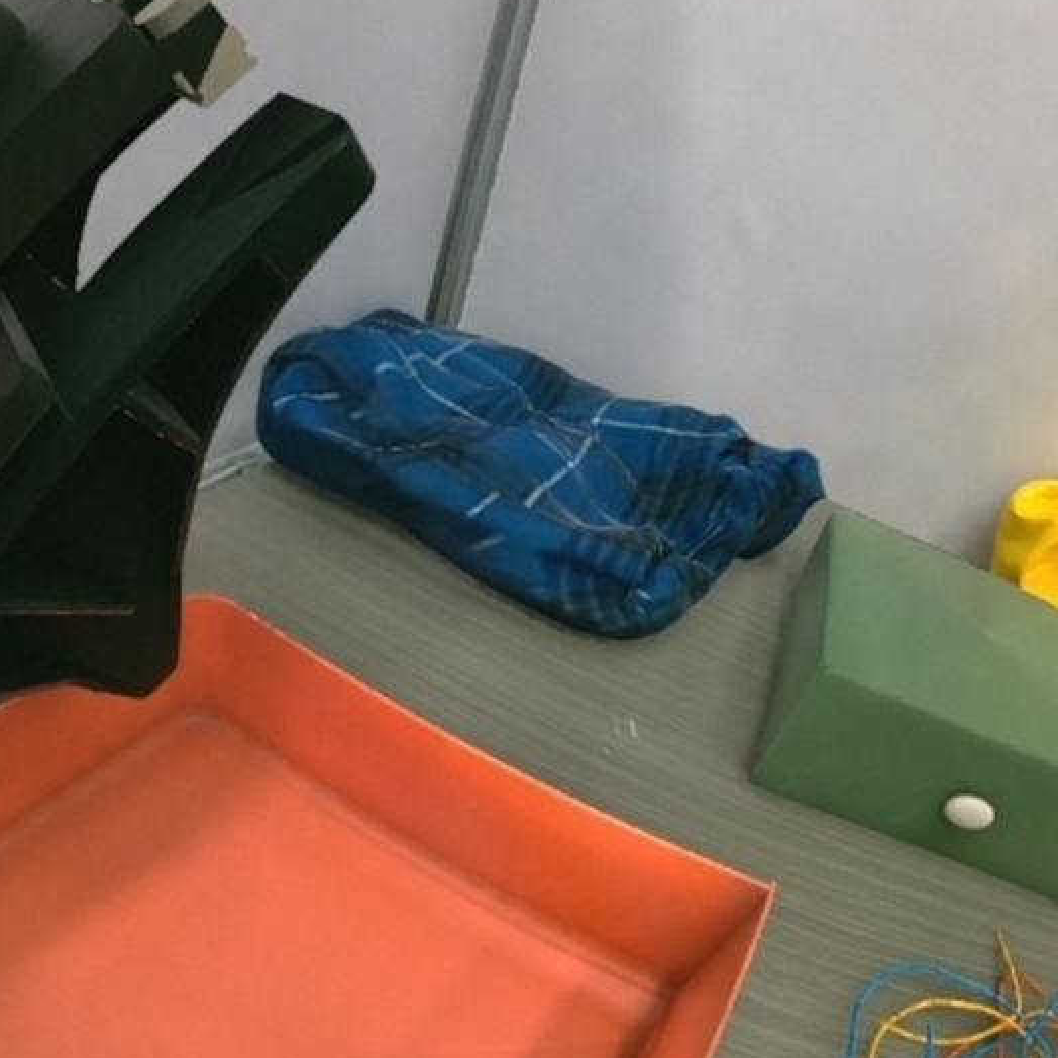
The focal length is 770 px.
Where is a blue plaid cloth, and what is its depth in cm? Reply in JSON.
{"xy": [509, 443], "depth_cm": 42.6}
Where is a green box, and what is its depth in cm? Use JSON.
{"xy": [976, 683], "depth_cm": 28.0}
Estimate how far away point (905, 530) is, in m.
0.58
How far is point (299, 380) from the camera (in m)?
0.43
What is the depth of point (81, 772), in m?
0.22
